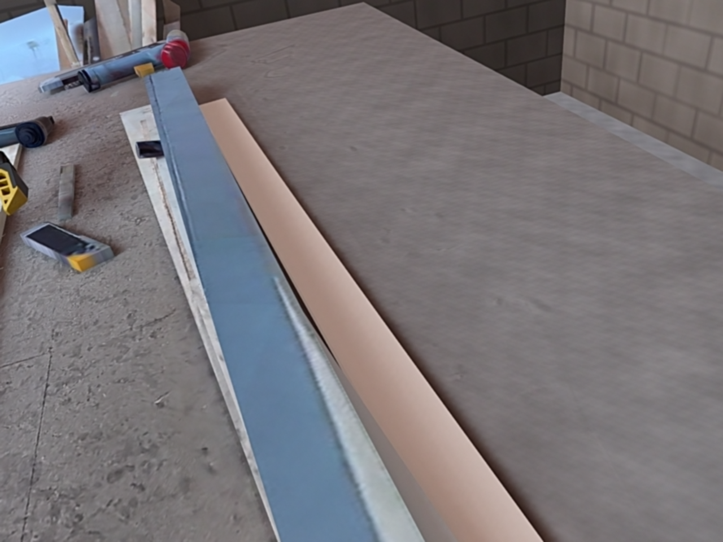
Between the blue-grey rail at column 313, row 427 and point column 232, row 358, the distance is 4.5 in.
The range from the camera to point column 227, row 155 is 41.0 in.
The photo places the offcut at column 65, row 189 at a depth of 40.7 in.
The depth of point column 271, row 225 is 32.4 in.
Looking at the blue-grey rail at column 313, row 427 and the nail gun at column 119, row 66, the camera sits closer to the blue-grey rail.
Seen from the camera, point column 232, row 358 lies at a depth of 20.5 in.
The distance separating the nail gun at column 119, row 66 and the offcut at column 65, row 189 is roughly 25.3 in.
